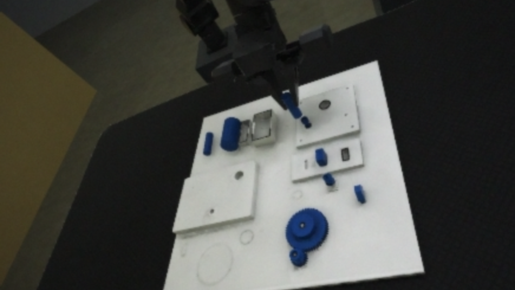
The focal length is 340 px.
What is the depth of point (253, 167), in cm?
57.0
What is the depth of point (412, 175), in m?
0.465
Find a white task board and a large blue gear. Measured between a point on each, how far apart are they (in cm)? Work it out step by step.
White task board: pixel (253, 181), depth ≈ 55.1 cm
Large blue gear: pixel (315, 233), depth ≈ 45.5 cm
Offset in the image plane ≈ 11.7 cm
Depth offset = 55.1 - 45.5 = 9.6 cm
Total distance = √(offset in the image plane² + depth offset²) = √(11.7² + 9.6²) = 15.1 cm
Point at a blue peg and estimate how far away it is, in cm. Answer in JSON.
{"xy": [286, 100], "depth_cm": 52.1}
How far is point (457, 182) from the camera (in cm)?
43.4
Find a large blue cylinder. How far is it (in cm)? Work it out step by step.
Position in the image: (230, 145)
Edges: (228, 151), (233, 117)
Size in the image = √((233 - 228)² + (151 - 117)²) = 34 px
Physical size ≈ 6.6 cm
Distance = focal length × physical size / size in the image = 340 × 6.6 / 34 = 66.0 cm
